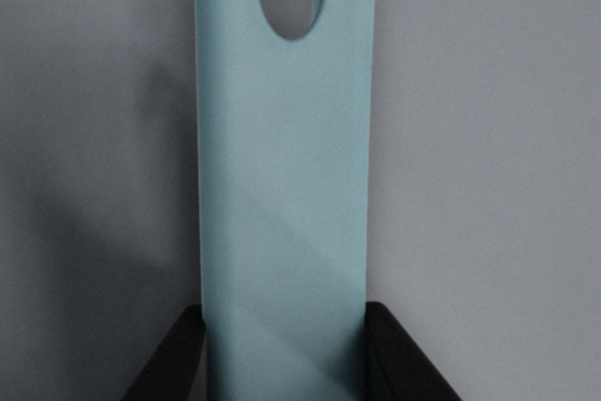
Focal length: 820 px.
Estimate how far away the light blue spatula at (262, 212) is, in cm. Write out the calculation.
Actual size: about 2.1 cm
Endpoints: (199, 212), (366, 212)
Size in pixels = 366 - 199 = 167 px
Depth = focal length * actual size / size in pixels = 820 * 2.1 / 167 = 10.3 cm
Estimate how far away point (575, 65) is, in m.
0.132
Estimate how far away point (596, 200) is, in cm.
13.0
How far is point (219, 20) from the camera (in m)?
0.097
